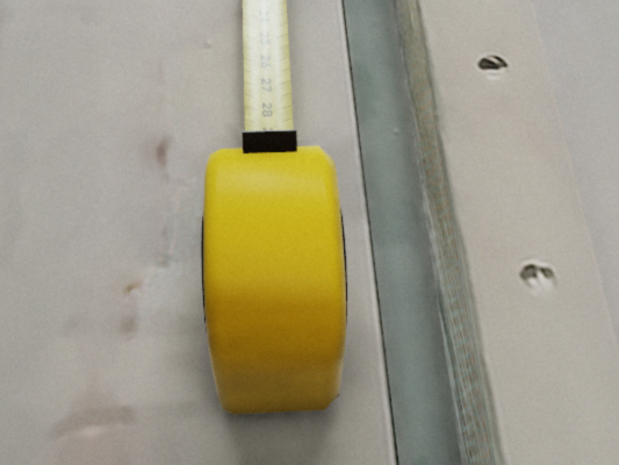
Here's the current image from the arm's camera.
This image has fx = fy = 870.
The yellow tape measure located at (297,219) to the spot at (36,257), how far (cm)? Digits only.
9.7
What is the Euclidean distance between the spot at (450,255) and the spot at (1,22) (cm)? Digits only.
17.4
I'm trying to tell which is farther from the camera, the yellow tape measure located at (297,219) or the spot at (36,257).
spot at (36,257)
Tell me: the spot at (569,407) or the spot at (132,306), which is nearer the camera?
spot at (569,407)
Along the viewing direction, how far away is the spot at (450,255) (cm)? Digits only.
24.7
which is deeper the spot at (1,22) or the spot at (294,303)
spot at (1,22)
what depth is the spot at (259,229) at
[cm] Digits only.
19.6
how far apart the spot at (259,229) and the spot at (569,407)
[cm] Digits only.
9.0
